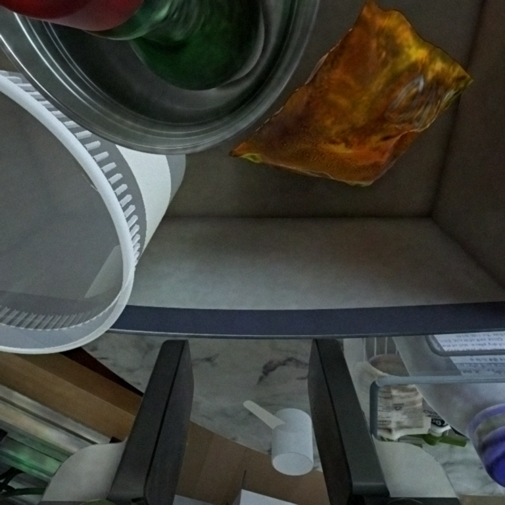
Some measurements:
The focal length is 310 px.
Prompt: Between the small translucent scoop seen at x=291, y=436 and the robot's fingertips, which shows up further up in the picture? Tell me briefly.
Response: The robot's fingertips are further up in the picture.

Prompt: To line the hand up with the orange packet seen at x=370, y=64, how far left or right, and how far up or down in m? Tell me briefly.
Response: Move 0.038 m right and 0.077 m up.

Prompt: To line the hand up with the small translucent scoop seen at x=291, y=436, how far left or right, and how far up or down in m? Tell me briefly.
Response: Move 0.041 m right and 0.253 m down.

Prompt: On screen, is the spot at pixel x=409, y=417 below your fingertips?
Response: Yes.

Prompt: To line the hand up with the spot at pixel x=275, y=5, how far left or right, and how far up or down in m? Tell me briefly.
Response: Move 0.012 m right and 0.106 m up.

